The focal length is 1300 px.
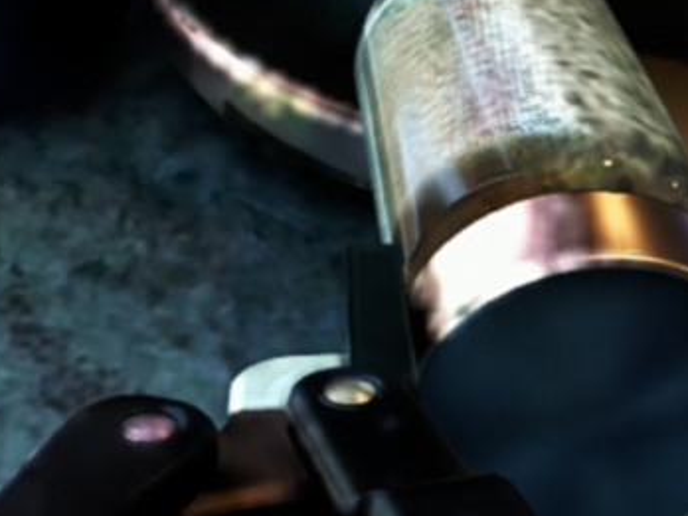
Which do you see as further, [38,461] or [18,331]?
[18,331]

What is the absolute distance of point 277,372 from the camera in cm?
13.7

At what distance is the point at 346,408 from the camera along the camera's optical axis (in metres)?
0.12

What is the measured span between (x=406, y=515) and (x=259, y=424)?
34 millimetres

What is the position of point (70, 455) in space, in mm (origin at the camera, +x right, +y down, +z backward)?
(-23, 17, -111)

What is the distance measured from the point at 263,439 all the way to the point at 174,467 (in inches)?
0.62

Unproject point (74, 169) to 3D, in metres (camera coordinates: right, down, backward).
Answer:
(-0.056, -0.019, -0.269)

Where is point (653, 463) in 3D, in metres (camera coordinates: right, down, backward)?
(0.036, 0.024, -0.156)

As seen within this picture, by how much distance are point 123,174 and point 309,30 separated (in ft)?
0.16

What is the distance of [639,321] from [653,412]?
1.4cm

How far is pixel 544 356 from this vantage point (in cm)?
14.6

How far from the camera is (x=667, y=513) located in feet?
0.53

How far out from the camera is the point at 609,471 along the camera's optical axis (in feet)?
0.51

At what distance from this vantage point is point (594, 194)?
149mm

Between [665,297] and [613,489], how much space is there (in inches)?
1.12

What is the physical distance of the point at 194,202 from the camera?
0.26m

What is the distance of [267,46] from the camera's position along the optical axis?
266 millimetres

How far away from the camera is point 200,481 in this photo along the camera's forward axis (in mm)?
114

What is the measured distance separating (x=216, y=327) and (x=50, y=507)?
13.3 cm
